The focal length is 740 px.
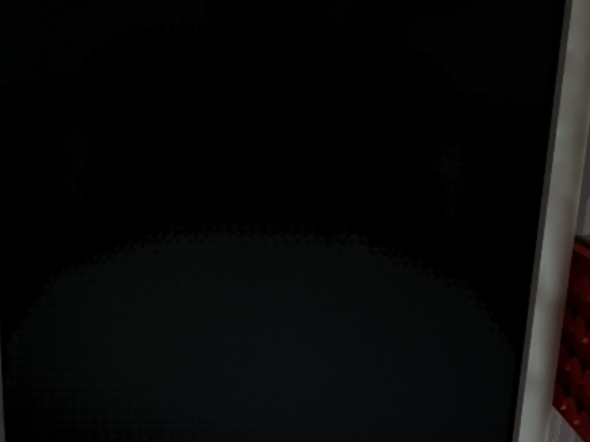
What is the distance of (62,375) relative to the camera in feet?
0.296

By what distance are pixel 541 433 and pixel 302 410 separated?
30 mm

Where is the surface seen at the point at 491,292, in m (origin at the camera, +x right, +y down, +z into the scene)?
(0.023, 0.008, 0.090)

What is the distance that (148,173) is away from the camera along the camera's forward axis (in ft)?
0.276

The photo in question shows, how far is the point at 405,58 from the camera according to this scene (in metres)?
0.082

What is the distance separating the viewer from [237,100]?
0.270 ft

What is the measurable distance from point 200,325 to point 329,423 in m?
0.021

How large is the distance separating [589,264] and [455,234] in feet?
0.054

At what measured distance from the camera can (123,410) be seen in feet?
0.301

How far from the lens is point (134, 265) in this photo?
0.087m

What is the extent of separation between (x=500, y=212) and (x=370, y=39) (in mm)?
25

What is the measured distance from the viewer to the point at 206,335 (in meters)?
0.090

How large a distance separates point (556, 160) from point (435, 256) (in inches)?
0.69

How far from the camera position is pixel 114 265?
8.7cm

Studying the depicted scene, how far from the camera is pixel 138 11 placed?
0.260 feet

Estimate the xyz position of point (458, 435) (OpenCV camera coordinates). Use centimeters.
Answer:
(2.0, 2.7, 9.5)

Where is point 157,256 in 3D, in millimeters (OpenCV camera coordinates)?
(-16, 4, 87)
